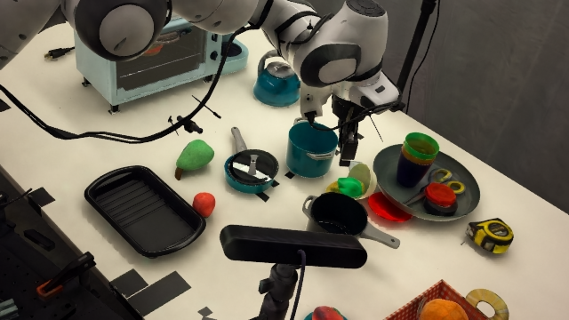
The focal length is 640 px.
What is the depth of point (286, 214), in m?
1.352
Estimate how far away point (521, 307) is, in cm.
124.7
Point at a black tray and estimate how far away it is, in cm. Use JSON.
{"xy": [137, 208], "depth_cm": 130.2}
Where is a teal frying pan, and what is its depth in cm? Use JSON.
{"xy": [234, 183], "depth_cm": 137.4}
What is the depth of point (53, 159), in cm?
138.1
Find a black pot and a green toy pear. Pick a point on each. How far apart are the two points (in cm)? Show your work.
Black pot: pixel (344, 208), depth ≈ 131.1 cm
Green toy pear: pixel (204, 156), depth ≈ 139.1 cm
Offset across the image ≈ 31.7 cm
Depth offset = 139.1 − 131.1 = 8.0 cm
Total distance = √(offset across the image² + depth offset²) = √(31.7² + 8.0²) = 32.7 cm
